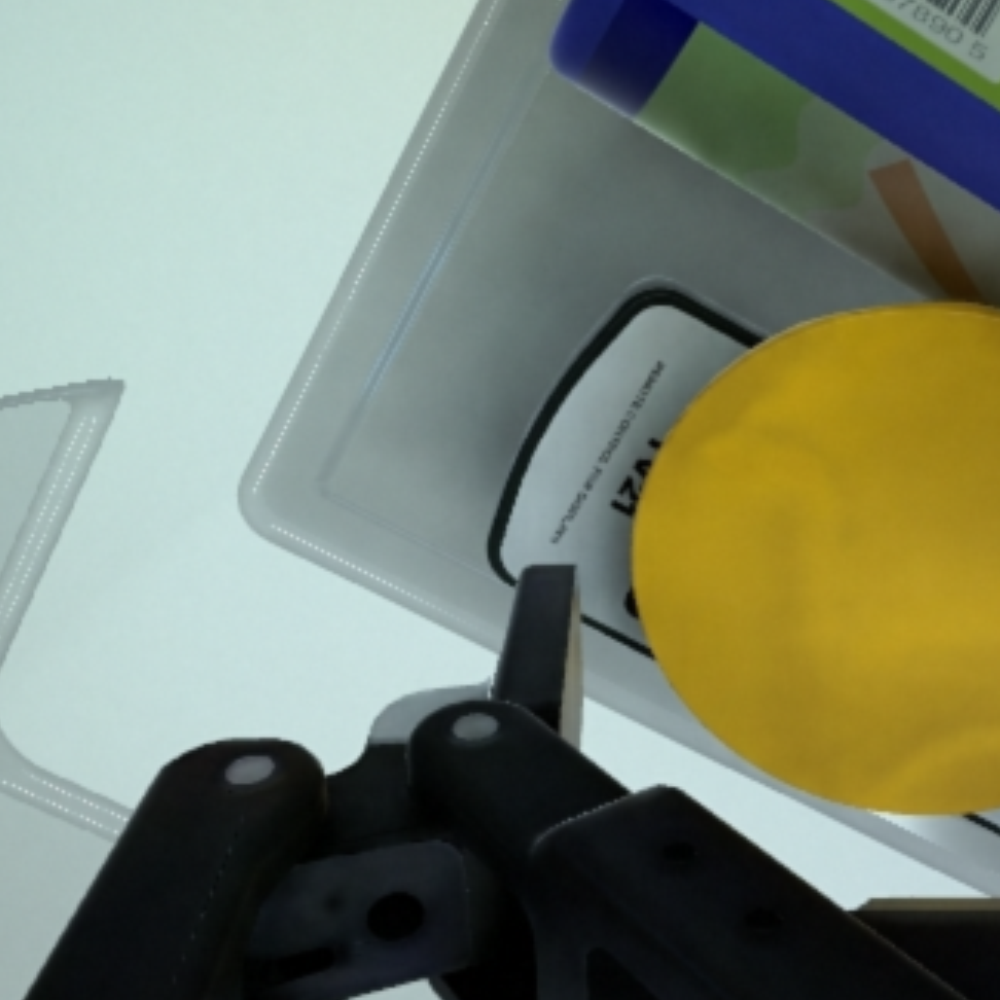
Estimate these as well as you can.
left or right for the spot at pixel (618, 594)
Left.

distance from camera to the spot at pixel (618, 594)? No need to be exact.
Roughly 0.19 m.

